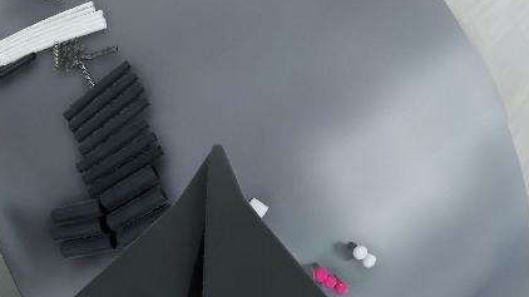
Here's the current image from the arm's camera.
For the fingertips to be even with the tube at (99,87), the arm must advance 64 mm.
The distance separating the point at (374,69) from the fingertips is 120 mm.
Ignoring sideways offset, the black tube at (139,208) is ahead of the fingertips along the tool axis by 15 mm.
